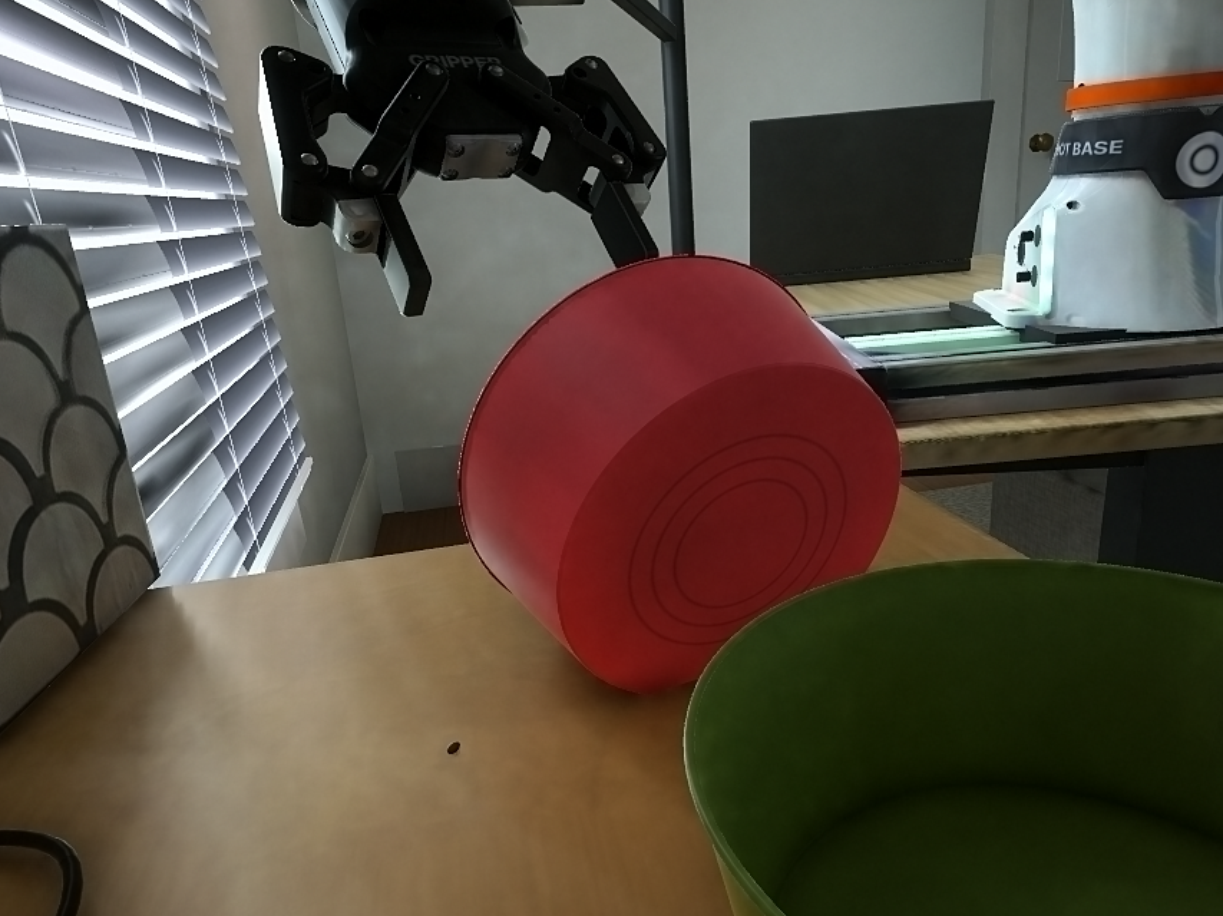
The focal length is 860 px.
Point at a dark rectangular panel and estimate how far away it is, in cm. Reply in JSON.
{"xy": [812, 228], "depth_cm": 135.5}
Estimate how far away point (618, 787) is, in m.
0.192
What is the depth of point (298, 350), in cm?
175.7
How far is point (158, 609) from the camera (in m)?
0.301
